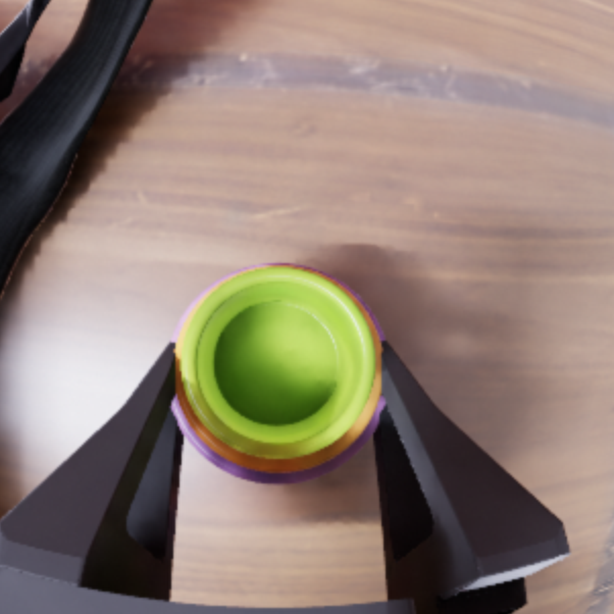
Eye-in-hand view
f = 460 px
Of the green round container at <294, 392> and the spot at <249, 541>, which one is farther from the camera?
The spot at <249, 541>.
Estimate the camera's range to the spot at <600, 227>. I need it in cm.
19.6 cm.
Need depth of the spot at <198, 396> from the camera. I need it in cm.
11.2 cm.
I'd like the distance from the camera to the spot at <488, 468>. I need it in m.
0.082 m.
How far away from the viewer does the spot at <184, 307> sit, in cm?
18.1 cm.
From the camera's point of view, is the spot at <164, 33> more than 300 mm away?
No.
